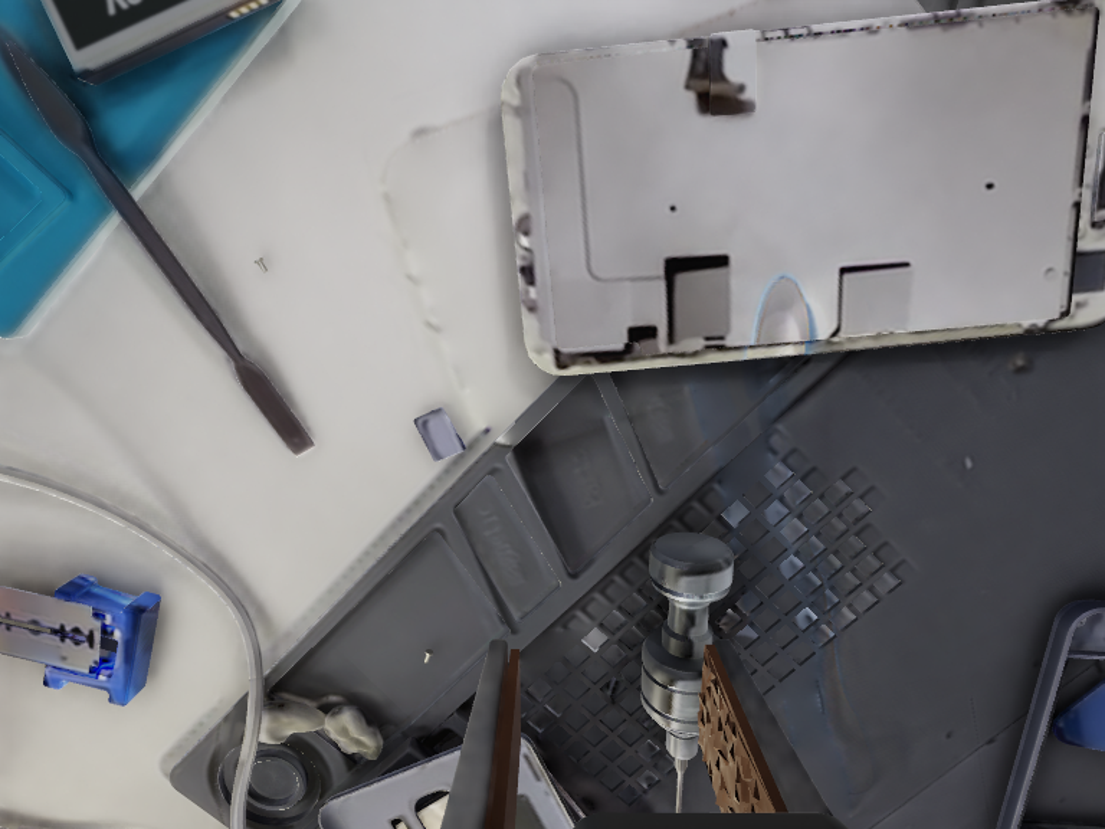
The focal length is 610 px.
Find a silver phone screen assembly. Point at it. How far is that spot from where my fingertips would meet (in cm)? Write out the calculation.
Where the fingertips would meet: at (609, 692), depth ~ 13.9 cm
Silver phone screen assembly: at (897, 242), depth ~ 15.4 cm
Ahead = object depth - fingertip depth = 15.4 - 13.9 = 1.5 cm
Right of the fingertips ~ 7.4 cm
Down from the fingertips ~ -10.7 cm
Total distance = sqrt(ahead**2 + right**2 + down**2) = sqrt(1.5**2 + 7.4**2 + (-10.7)**2) = 13.1 cm
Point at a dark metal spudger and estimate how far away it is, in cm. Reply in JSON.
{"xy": [78, 141], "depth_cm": 15.1}
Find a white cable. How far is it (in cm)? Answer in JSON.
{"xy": [252, 668], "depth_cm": 18.4}
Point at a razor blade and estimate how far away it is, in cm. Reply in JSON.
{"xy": [32, 639], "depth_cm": 18.0}
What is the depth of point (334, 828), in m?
0.188
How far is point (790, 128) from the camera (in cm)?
14.8
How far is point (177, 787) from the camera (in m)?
0.200
